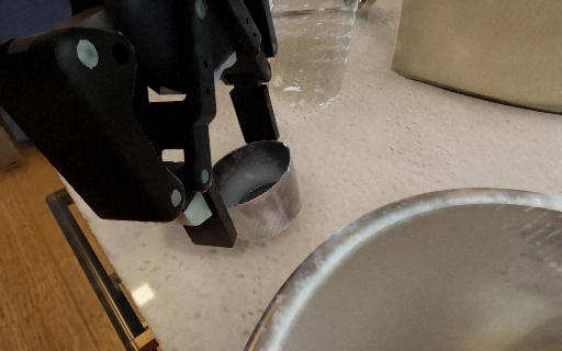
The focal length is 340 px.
<question>I want to know how far the drawer handle at [79, 244] is from the camera. (in metres)</question>
<answer>0.265</answer>
<question>I want to know how far the spot at [25, 15] is from the camera. (in metres)</question>
<answer>1.186</answer>
<question>I want to know how far the spot at [79, 269] is from the camera. (in metres)</question>
<answer>1.141</answer>
<question>I want to know how far the spot at [93, 79] is from the camera. (in metres)</question>
<answer>0.077</answer>
<question>I want to know how far the spot at [557, 6] is from the camera. (in metres)</question>
<answer>0.248</answer>
